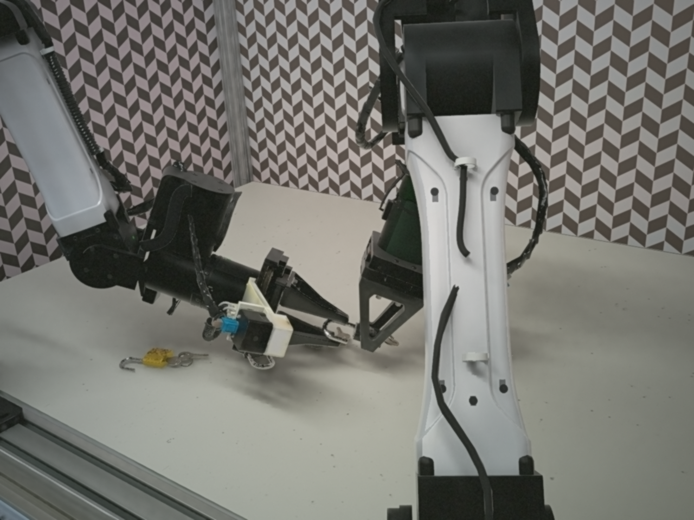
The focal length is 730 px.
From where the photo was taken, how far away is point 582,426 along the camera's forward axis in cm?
66.3

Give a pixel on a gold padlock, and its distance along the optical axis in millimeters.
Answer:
[150, 359], 801 millimeters

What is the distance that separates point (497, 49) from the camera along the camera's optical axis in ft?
1.33

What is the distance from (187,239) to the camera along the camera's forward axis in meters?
0.71

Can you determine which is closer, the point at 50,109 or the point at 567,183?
the point at 50,109

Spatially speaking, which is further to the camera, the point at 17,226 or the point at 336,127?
the point at 336,127

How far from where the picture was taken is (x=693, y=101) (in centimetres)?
96.5

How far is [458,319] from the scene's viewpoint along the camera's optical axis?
1.271ft

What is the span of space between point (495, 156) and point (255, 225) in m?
0.84

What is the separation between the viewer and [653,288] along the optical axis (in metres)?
0.91

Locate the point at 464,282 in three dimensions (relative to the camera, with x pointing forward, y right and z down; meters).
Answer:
(0.390, 0.063, 0.012)

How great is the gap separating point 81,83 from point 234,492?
81.3 centimetres

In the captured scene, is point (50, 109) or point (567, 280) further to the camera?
point (567, 280)

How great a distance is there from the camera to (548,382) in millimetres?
731

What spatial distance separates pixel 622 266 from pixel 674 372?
26.4cm

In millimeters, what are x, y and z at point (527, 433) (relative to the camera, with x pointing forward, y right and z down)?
(658, 163, 157)

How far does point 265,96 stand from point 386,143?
0.923ft

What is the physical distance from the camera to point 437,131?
397mm
